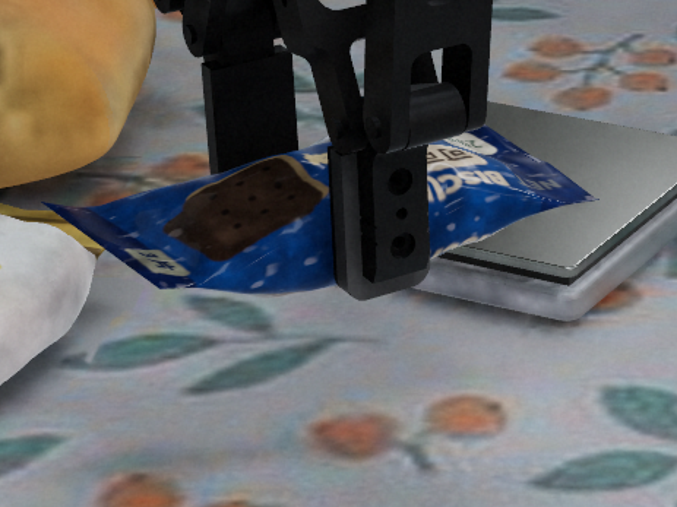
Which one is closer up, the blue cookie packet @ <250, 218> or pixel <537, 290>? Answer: The blue cookie packet @ <250, 218>
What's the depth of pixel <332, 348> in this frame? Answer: 70.5 centimeters
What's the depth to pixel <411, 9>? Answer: 53.6 centimeters
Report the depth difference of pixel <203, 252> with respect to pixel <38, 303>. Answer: -9.1 centimeters
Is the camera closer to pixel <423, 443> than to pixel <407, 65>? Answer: No
